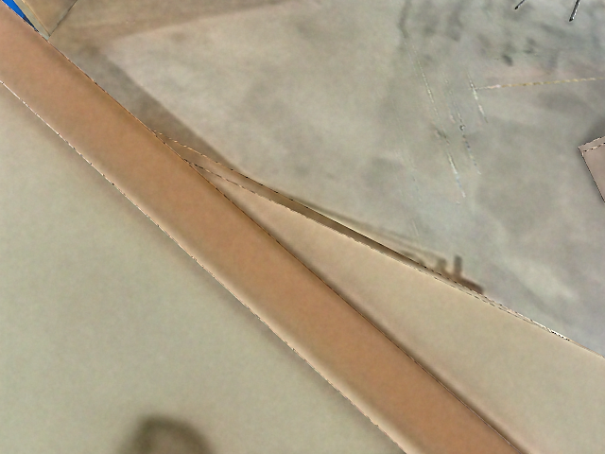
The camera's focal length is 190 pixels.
<question>Relative to the camera, is the long brown wood strip @ (406, 407) nearer than the point at (248, 166)? Reply YES or NO.</question>
<answer>YES.</answer>
<question>What's the straight distance from the point at (49, 382) over to the long brown wood strip @ (406, 407) in millimetres?</question>
<answer>That's roughly 127 mm.</answer>
<question>What's the depth to the point at (49, 382) in millimetres?</question>
<answer>About 70 mm.</answer>
<question>quick q: the point at (186, 303) farther from cam than the point at (420, 43)? Reply YES or NO.</question>
<answer>NO.</answer>
